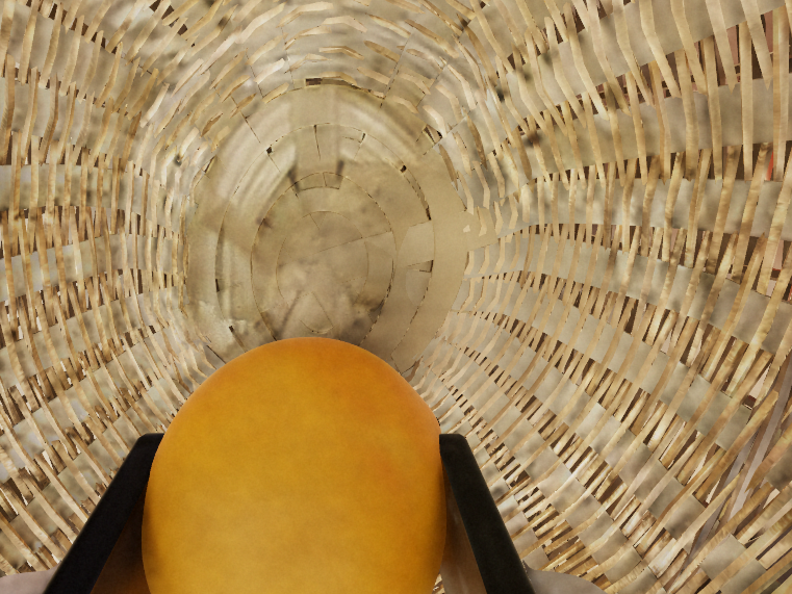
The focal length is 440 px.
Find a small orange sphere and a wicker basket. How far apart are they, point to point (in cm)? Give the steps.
Small orange sphere: pixel (329, 516), depth ~ 6.2 cm
Wicker basket: pixel (772, 425), depth ~ 7.0 cm
Difference across the image ~ 7.2 cm
Depth difference = 7.0 - 6.2 = 0.8 cm
Total distance = sqrt(difference across the image**2 + depth difference**2) = sqrt(7.2**2 + 0.8**2) = 7.2 cm
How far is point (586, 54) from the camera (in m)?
0.070
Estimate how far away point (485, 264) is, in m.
0.100
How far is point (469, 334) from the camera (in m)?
0.109
